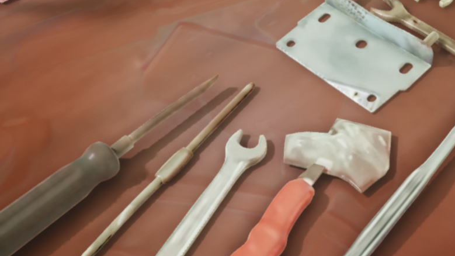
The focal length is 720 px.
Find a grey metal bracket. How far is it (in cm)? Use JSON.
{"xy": [322, 52], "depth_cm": 43.9}
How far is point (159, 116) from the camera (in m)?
0.394
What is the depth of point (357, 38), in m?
0.447
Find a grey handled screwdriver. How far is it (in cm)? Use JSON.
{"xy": [62, 196], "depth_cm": 35.4}
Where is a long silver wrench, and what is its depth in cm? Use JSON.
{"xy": [377, 228], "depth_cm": 34.2}
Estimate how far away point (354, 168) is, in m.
0.372
